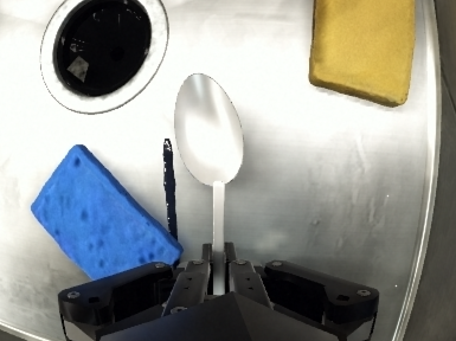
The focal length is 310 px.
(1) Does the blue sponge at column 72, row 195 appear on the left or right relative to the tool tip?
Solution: Pretty sure it's left.
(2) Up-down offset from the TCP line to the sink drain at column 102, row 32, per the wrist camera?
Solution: Move 17.6 centimetres up.
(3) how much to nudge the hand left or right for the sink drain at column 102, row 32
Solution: For the sink drain at column 102, row 32: 10.3 centimetres left.
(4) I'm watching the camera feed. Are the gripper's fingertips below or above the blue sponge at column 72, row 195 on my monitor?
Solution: The gripper's fingertips appear below the blue sponge at column 72, row 195 in the picture.
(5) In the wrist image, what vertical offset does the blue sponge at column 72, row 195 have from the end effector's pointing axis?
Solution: Roughly 3.7 centimetres up.
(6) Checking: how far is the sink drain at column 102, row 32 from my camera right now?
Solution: About 24.2 centimetres.
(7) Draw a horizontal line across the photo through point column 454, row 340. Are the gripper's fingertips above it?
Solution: Yes.
